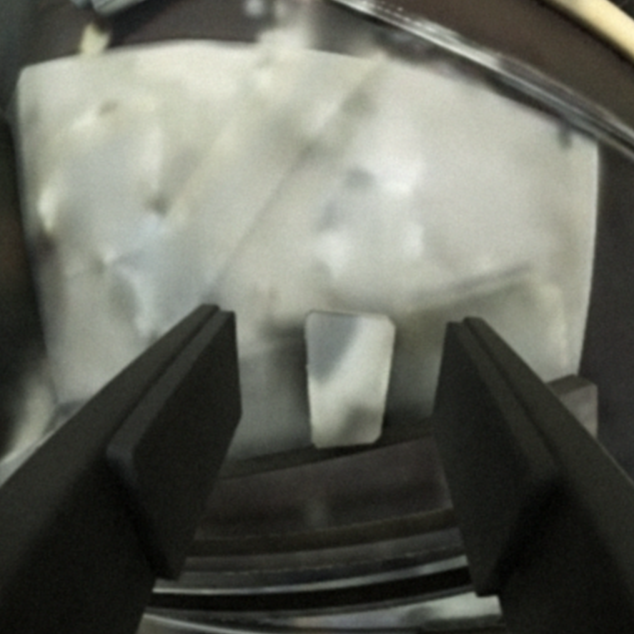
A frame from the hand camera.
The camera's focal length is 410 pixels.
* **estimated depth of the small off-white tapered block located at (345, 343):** 9.7 centimetres
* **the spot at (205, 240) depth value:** 11.1 centimetres
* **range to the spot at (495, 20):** 10.1 centimetres
